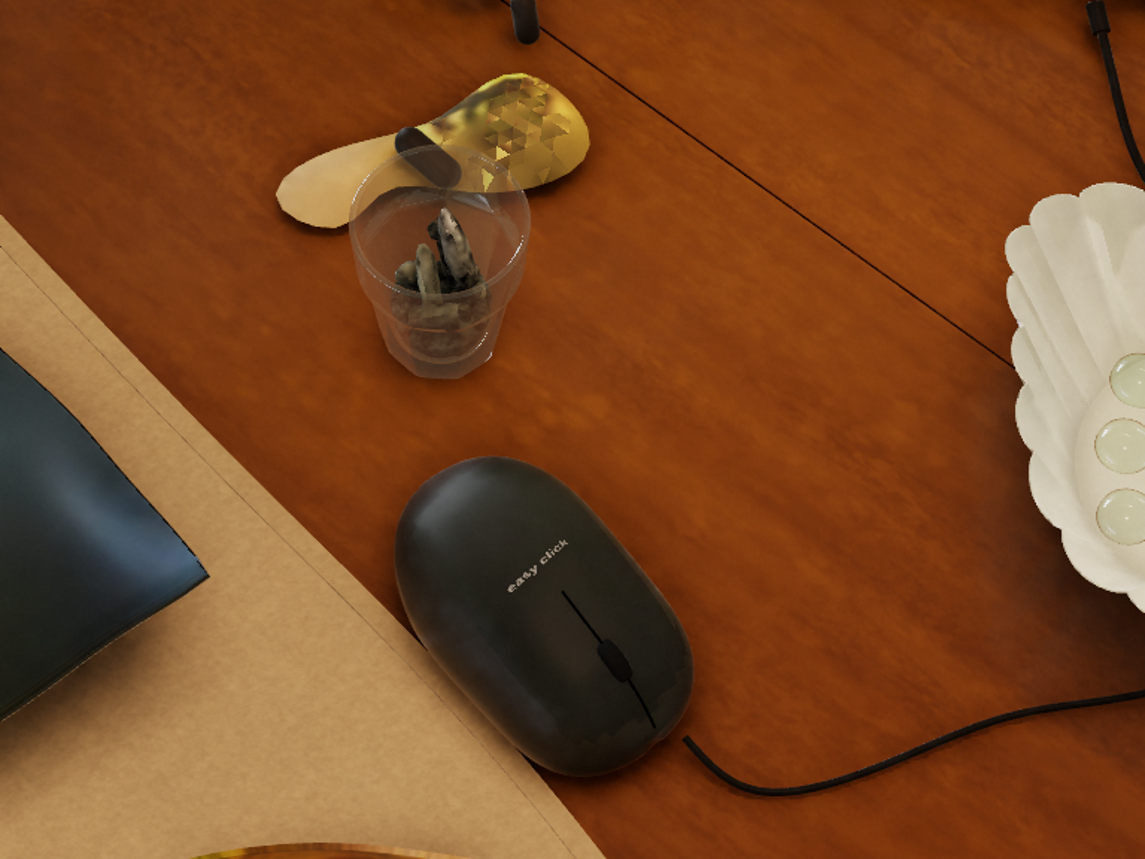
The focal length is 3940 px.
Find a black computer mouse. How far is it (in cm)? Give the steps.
Location: (567, 585)
Endpoints: (426, 481), (651, 747)
Apparent size = √((651 - 426)² + (747 - 481)²) = 348 px
True size ≈ 10.3 cm
Depth = focal length × true size / apparent size = 3940 × 10.3 / 348 = 116.6 cm
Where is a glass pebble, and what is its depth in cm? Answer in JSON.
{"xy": [1120, 454], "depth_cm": 116.1}
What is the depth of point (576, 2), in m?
1.24
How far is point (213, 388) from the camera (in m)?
1.17
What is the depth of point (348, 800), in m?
1.11
